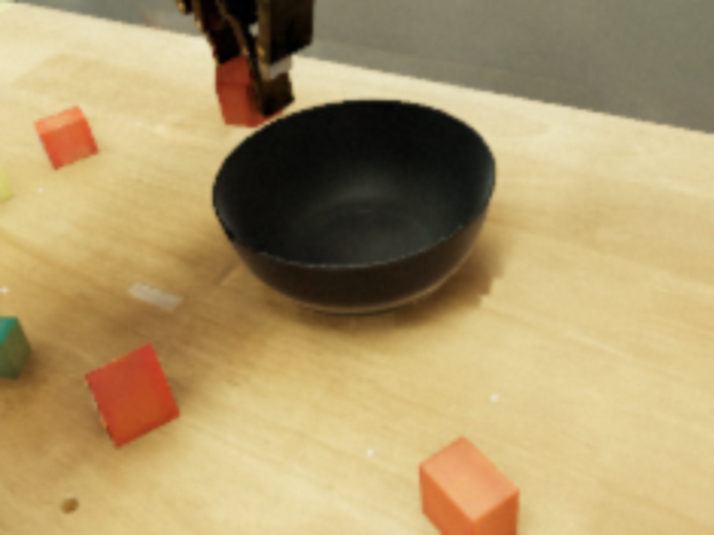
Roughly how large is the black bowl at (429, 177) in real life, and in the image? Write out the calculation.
Physical size ≈ 16.4 cm
Edge pixels: (213, 208), (488, 208)
Size in pixels = 488 − 213 = 275 px
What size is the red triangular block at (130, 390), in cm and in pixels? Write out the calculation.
Physical size ≈ 4.6 cm
Edge pixels: (115, 359), (151, 431)
Size in pixels = √((151 − 115)² + (431 − 359)²) = 80 px
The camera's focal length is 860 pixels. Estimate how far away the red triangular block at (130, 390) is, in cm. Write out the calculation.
Depth = focal length × physical size / size in pixels = 860 × 4.6 / 80 = 49.4 cm
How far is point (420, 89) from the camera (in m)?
0.711
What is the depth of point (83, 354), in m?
0.538
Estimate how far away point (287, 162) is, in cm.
59.8
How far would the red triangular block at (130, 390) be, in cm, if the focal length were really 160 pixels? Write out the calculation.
Depth = focal length × physical size / size in pixels = 160 × 4.6 / 80 = 9.2 cm
